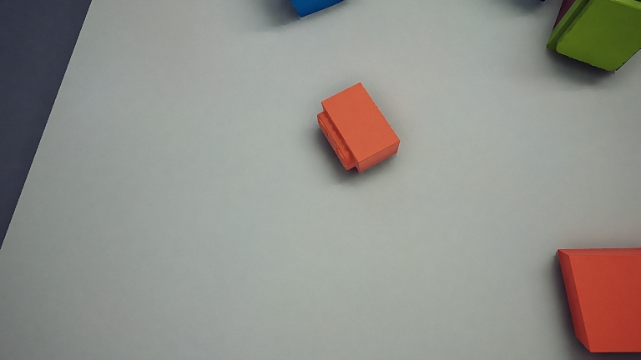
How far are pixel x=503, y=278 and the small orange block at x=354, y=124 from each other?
About 3.3in apart.

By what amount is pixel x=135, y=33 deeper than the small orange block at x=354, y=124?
Estimated 1.6in.

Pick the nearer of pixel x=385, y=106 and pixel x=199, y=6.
The nearer one is pixel x=385, y=106.

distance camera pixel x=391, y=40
6.9in or so.

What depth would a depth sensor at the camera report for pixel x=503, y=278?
Its depth is about 5.4in.

